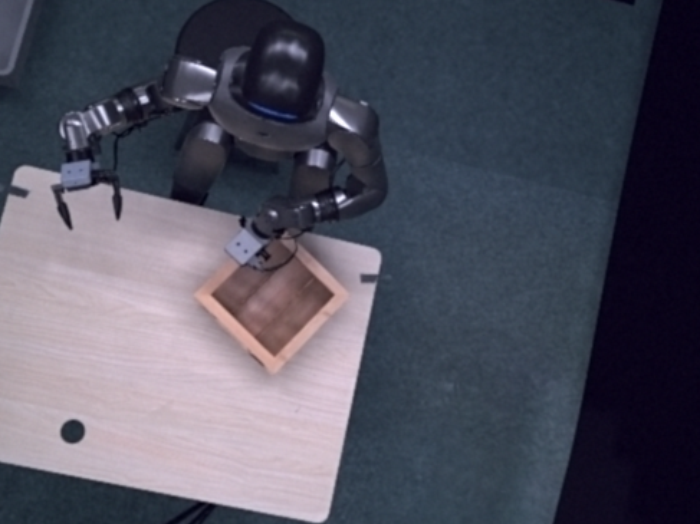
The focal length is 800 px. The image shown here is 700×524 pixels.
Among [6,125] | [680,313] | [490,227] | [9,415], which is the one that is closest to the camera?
[9,415]

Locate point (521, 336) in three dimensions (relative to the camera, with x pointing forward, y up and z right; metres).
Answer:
(2.454, -0.230, 0.525)

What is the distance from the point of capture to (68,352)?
5.343ft

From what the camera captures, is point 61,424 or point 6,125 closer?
point 61,424

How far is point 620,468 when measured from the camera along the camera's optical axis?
2005mm

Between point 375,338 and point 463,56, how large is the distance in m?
0.950

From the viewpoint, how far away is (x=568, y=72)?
2.623 metres

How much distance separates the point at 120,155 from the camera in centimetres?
233.0

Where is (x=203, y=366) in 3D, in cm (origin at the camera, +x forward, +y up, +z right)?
(167.0, -22.0, -30.8)

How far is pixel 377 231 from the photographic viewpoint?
2.428m

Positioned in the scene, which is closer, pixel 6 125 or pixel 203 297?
pixel 203 297

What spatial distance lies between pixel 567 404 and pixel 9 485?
5.320 feet

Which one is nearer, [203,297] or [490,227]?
[203,297]

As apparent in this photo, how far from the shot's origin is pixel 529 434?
2411 millimetres

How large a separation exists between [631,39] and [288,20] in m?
1.902

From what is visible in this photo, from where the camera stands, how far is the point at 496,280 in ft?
8.099

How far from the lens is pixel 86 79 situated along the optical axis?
2349 millimetres

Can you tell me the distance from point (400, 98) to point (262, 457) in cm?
129.7

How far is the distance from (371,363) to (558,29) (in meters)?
1.268

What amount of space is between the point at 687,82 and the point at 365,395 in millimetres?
1268

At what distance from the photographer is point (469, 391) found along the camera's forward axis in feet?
7.872

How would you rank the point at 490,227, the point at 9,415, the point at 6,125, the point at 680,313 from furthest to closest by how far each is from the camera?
the point at 490,227
the point at 6,125
the point at 680,313
the point at 9,415

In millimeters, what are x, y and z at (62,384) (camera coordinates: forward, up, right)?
(1617, -249, -585)
